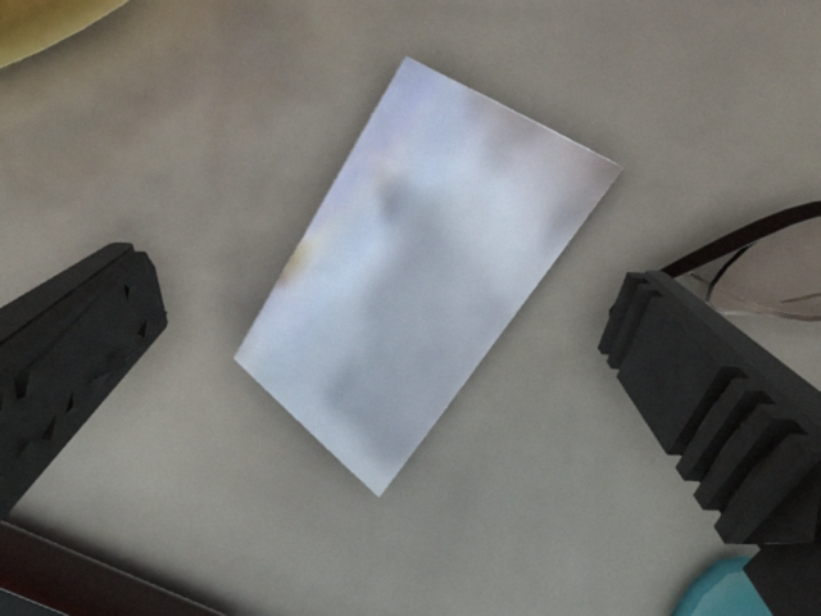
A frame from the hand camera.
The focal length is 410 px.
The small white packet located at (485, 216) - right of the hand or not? yes
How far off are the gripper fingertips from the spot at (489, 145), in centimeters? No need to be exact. About 4cm.
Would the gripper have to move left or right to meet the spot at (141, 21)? Should be left.
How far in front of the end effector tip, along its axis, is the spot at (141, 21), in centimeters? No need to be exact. About 3cm, forward only.
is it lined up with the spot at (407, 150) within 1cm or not no
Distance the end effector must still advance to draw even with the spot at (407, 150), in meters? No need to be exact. 0.02m forward.
